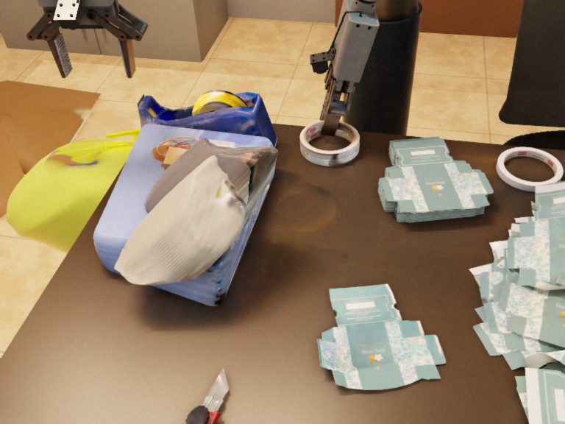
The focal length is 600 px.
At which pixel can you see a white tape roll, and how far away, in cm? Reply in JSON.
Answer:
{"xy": [531, 188], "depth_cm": 89.0}

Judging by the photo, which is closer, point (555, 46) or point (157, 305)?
point (157, 305)

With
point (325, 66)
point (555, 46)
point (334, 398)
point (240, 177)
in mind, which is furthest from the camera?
point (555, 46)

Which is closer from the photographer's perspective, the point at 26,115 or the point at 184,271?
the point at 184,271

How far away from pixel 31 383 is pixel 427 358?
45.4 cm

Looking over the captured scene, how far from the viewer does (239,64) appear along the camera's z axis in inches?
108.12

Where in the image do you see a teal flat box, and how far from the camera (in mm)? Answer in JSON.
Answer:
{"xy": [427, 164], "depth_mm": 903}

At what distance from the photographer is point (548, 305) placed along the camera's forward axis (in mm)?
723

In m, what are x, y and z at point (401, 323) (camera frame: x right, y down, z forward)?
(0.143, 0.134, 0.727)

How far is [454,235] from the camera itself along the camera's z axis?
2.745 ft

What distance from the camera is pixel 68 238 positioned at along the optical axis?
1152 millimetres

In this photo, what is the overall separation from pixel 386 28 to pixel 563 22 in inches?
20.10

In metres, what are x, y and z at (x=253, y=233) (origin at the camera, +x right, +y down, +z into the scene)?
(-0.041, 0.031, 0.854)

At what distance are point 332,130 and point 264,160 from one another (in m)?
0.30

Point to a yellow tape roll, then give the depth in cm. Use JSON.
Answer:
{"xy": [224, 98], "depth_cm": 92.4}

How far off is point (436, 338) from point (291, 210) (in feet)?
0.94

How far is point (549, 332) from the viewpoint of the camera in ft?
2.29

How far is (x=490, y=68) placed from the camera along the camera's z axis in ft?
8.67

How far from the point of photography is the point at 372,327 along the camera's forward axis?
28.51 inches

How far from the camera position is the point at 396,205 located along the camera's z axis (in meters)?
0.86
